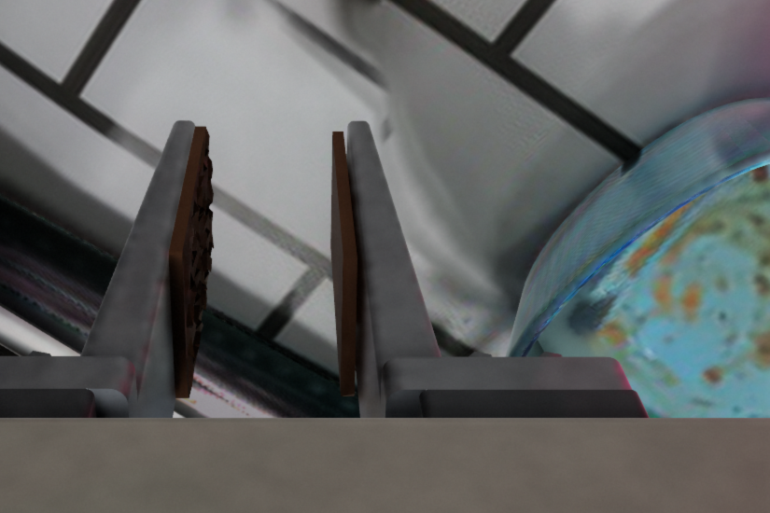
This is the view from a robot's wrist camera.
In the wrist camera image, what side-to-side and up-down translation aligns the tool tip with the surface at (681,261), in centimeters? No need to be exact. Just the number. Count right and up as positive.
[10, -4]
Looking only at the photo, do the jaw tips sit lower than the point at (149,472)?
no
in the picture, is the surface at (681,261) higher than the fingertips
no
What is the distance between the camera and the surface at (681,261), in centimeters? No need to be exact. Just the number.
27
